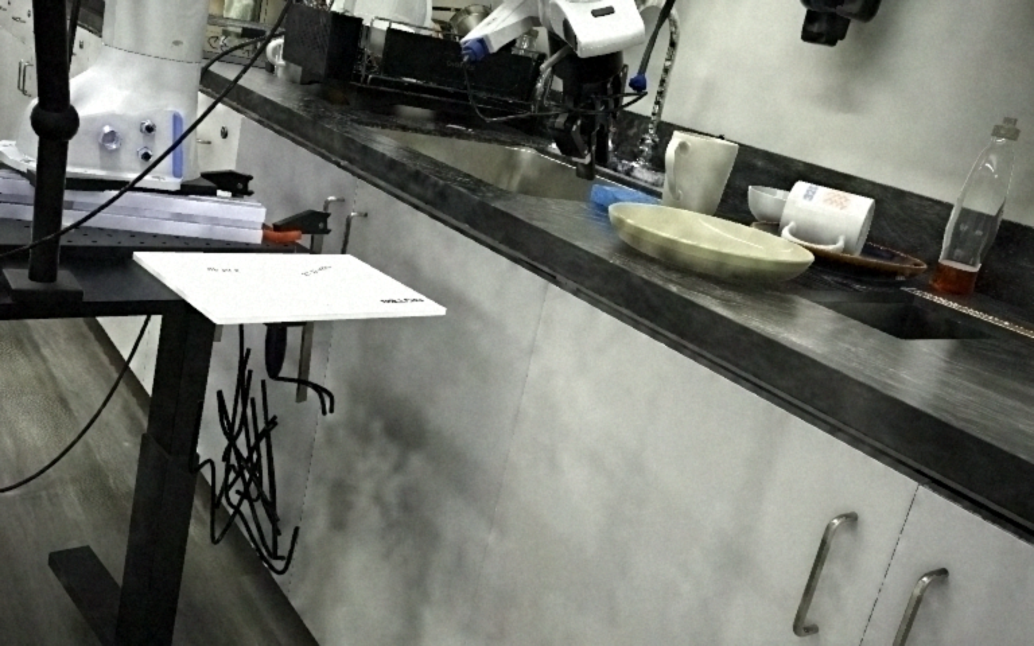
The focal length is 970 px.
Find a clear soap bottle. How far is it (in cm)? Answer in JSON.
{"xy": [967, 217], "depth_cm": 119.5}
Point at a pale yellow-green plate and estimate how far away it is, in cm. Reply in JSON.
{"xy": [708, 238], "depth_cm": 115.7}
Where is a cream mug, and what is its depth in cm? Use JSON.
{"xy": [691, 167], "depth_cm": 134.8}
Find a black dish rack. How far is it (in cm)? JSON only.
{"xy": [368, 93], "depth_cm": 177.1}
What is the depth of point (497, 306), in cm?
112.8
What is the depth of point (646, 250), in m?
1.00
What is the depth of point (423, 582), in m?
1.26
